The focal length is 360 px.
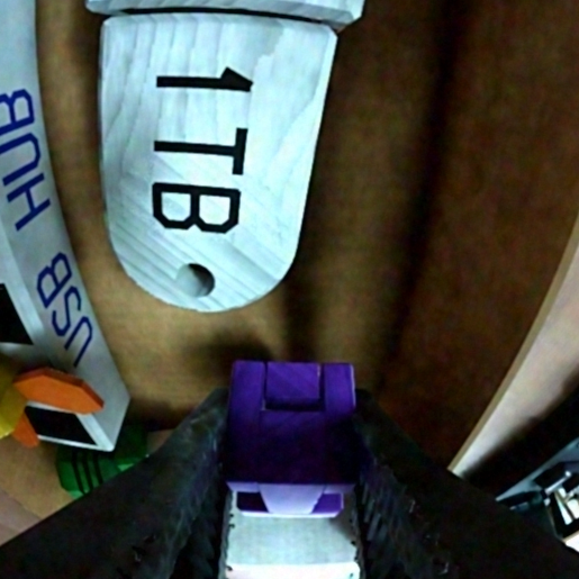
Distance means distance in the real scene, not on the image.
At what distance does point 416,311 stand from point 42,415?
0.15m

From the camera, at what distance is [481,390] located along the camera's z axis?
2.49 inches

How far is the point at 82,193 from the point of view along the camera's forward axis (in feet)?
0.30

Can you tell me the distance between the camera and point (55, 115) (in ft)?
0.25

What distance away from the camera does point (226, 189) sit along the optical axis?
0.230ft

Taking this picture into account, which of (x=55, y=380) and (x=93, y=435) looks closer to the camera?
(x=55, y=380)

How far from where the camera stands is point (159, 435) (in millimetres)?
147

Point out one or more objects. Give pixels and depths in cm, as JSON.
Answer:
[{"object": "propeller", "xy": [5, 381], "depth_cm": 8.5}, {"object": "lamp", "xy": [298, 422], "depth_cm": 7.6}, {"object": "usb stick", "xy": [200, 157], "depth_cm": 6.6}]

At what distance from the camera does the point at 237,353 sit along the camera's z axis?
0.13 meters

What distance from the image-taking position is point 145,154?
0.07 metres

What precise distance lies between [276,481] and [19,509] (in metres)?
0.51

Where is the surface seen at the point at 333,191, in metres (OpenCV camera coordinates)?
(0.012, -0.027, 0.094)

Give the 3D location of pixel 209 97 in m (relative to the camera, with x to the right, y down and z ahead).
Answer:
(-0.015, -0.036, 0.059)

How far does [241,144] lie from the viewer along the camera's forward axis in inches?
2.54

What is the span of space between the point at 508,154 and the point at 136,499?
0.273 ft

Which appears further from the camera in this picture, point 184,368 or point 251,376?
point 184,368

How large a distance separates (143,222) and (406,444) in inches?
2.82

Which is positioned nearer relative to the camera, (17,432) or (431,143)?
(431,143)
